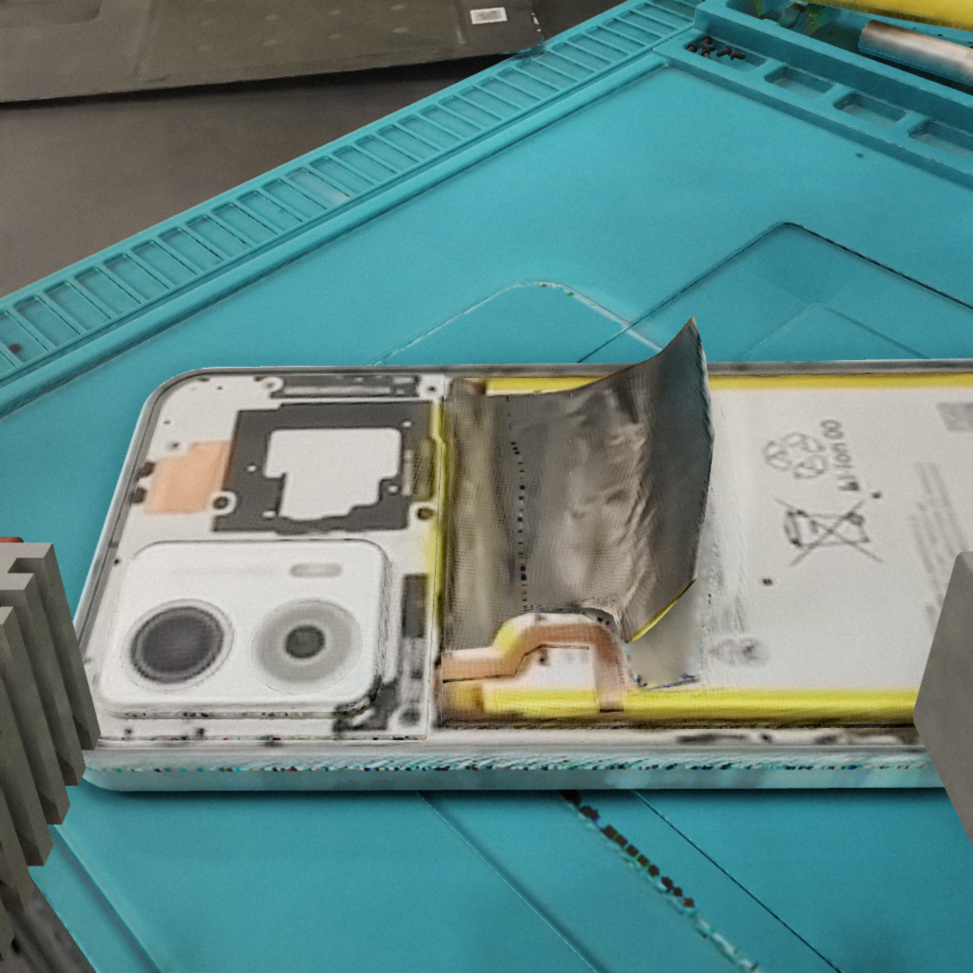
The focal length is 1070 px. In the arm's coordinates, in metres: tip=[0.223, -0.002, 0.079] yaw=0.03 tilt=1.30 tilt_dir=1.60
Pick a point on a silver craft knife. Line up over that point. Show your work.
Silver craft knife: at (944, 57)
Spot straight below the gripper: (510, 900)
Error right in the picture ≈ 0.107 m
Error up in the picture ≈ 0.197 m
Picture right, in the arm's axes = (cos(yaw), sin(yaw)) = (cos(0.03), sin(0.03)) = (1.000, 0.030)
Picture up, in the arm's axes = (-sin(yaw), cos(yaw)) = (-0.030, 1.000)
Move = error right · picture right + error up · picture up = 0.107 · (1.000, 0.030) + 0.197 · (-0.030, 1.000) = (0.101, 0.200) m
Goal = tip + move = (0.223, -0.002) + (0.101, 0.200) = (0.324, 0.198) m
Distance to move = √(0.101² + 0.200²) = 0.224 m
Already lined up (within 0.02 m)? 0.224 ≥ 0.02, so no
